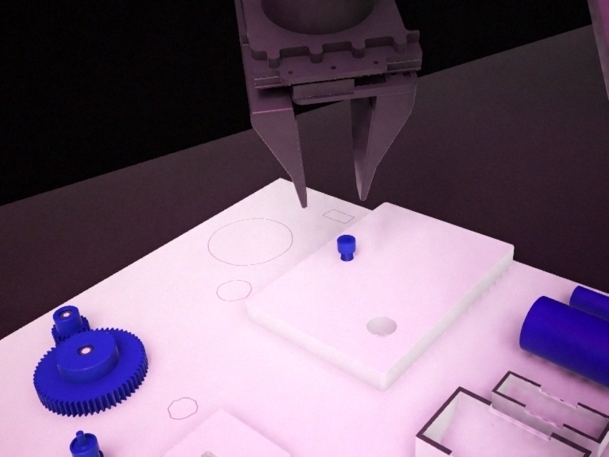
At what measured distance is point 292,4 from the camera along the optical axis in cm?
31.1

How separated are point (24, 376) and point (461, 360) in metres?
0.253

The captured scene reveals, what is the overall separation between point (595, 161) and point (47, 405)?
0.471m

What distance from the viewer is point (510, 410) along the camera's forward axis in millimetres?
341

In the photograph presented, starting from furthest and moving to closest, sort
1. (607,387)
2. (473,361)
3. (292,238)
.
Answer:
(292,238) → (473,361) → (607,387)

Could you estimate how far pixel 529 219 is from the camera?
0.514 meters

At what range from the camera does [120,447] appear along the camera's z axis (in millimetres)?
347

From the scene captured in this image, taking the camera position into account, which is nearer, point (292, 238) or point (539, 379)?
point (539, 379)

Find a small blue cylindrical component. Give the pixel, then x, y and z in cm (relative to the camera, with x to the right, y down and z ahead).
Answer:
[65,324], at (-14.3, 5.7, 40.7)

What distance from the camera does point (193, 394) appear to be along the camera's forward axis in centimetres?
37.5

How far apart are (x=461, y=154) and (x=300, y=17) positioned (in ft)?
1.097

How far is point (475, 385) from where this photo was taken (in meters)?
0.366

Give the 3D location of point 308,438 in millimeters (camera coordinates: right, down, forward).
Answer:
(2, 106, 343)

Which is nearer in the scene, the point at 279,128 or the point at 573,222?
the point at 279,128

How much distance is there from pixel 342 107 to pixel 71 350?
435 mm

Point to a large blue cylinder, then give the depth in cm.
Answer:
[544, 320], 36.2 cm

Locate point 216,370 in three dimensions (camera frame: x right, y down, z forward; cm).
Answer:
(-5.0, 8.1, 39.0)

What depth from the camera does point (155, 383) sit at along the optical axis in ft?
1.261

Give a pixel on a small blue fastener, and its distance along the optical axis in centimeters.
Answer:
[343, 242], 44.3 centimeters

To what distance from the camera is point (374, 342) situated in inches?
14.97
